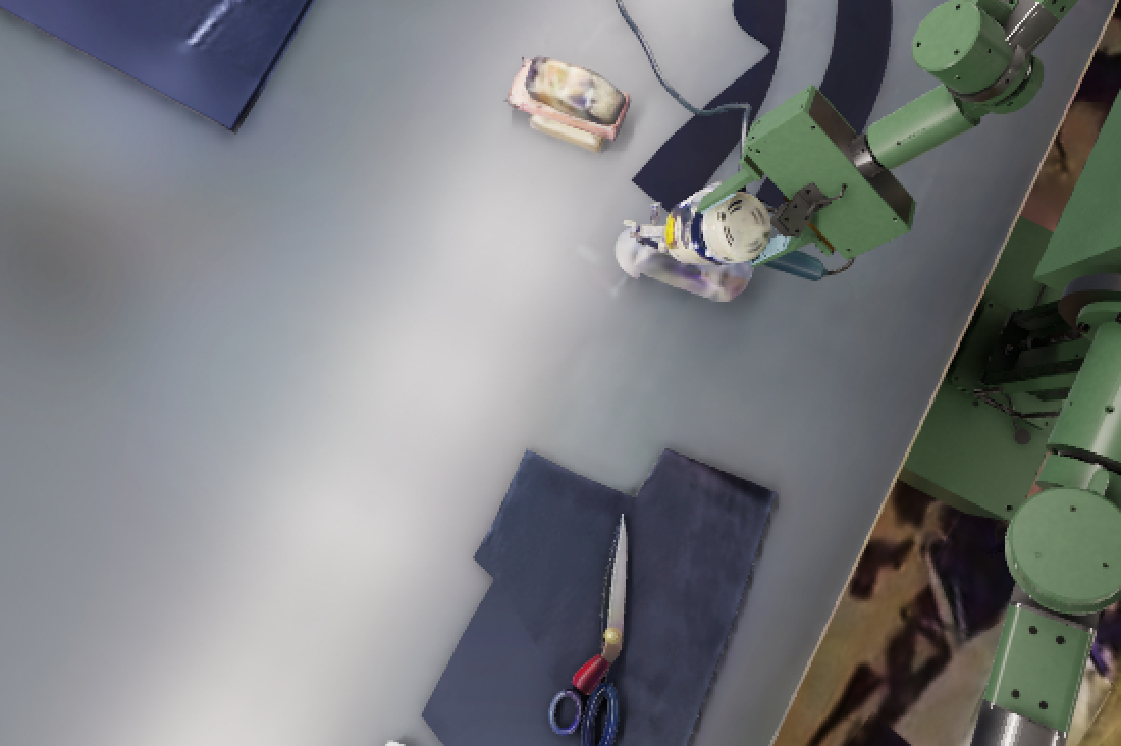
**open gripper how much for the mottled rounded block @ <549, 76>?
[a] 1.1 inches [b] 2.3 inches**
b

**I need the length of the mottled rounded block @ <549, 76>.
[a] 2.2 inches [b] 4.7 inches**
b

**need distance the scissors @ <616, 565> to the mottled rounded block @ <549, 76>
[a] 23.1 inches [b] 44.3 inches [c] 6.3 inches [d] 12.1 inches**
a

